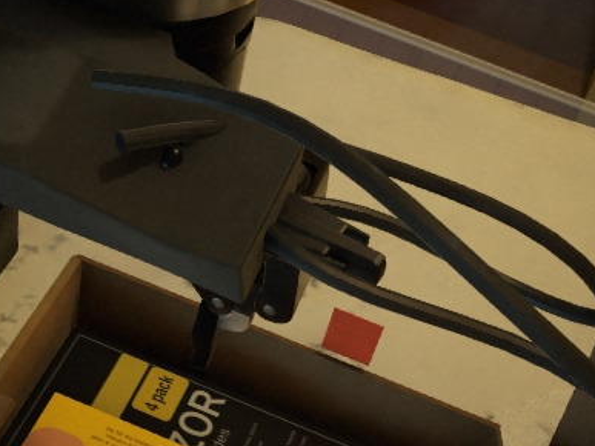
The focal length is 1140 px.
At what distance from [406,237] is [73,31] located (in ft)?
0.34

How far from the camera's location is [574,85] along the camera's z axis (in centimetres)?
224.6

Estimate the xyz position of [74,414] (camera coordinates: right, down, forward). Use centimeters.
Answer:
(-10.6, 9.1, 54.2)

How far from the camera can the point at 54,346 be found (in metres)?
0.61

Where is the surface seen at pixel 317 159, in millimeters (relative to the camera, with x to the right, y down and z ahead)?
(6, -21, 372)

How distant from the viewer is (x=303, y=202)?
0.27m

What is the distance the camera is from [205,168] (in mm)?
260

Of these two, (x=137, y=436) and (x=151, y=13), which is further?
(x=137, y=436)

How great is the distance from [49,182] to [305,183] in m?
0.13

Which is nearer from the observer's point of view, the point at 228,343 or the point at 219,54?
the point at 219,54

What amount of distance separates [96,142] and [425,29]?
208.1 cm

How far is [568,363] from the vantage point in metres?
0.19

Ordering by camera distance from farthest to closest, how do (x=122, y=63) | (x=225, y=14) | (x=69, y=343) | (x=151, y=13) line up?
(x=69, y=343), (x=225, y=14), (x=151, y=13), (x=122, y=63)

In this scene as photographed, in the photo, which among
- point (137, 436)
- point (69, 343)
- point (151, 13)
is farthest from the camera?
point (69, 343)

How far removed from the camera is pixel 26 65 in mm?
269

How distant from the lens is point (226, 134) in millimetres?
264

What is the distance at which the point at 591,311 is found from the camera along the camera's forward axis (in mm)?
297

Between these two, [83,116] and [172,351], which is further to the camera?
[172,351]

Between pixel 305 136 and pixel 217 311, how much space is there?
0.20 meters

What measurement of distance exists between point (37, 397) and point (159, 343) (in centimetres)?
7.7

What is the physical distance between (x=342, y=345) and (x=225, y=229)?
0.33 m

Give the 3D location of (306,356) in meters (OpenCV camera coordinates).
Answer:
(0.005, 0.068, 0.587)

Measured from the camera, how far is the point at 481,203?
27.3 cm
